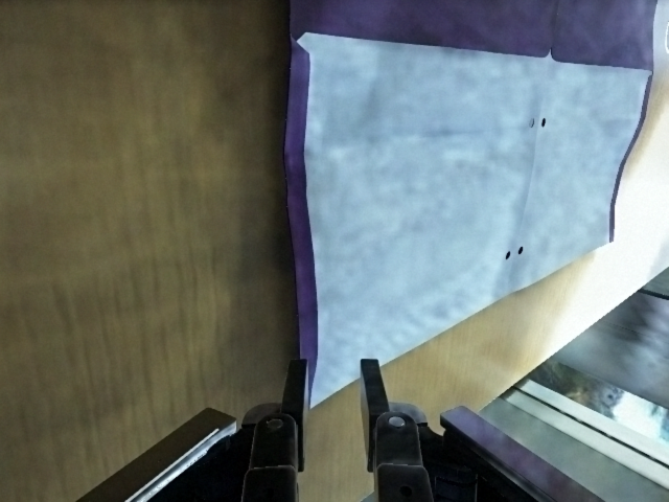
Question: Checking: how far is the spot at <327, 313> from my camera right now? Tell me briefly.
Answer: About 22.1 centimeters.

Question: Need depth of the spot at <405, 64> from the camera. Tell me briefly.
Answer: Its depth is about 22.0 centimeters.

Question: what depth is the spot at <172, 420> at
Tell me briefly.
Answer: Looks like 19.2 centimeters.

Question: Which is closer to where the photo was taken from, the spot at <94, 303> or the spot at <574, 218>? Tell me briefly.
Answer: The spot at <94, 303>.

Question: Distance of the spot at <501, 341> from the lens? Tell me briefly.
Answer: About 40.4 centimeters.

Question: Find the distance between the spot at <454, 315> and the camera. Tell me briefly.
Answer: Estimated at 32.9 centimeters.

